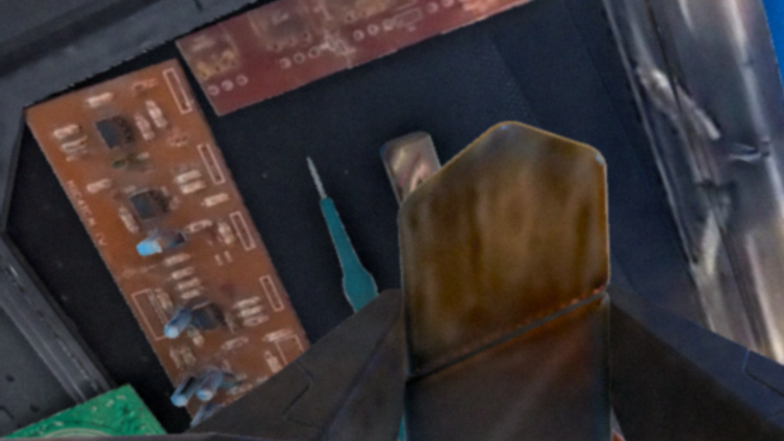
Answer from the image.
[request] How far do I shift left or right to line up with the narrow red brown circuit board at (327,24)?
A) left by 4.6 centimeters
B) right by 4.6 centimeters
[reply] A)
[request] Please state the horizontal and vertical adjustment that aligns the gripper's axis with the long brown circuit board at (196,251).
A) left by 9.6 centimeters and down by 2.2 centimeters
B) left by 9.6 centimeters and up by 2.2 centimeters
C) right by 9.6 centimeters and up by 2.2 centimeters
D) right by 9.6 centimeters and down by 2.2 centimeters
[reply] A)
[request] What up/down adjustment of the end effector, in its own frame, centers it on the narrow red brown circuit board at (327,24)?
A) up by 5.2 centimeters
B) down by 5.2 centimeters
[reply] A)
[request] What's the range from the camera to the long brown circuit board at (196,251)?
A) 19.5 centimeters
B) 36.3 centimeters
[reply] A)
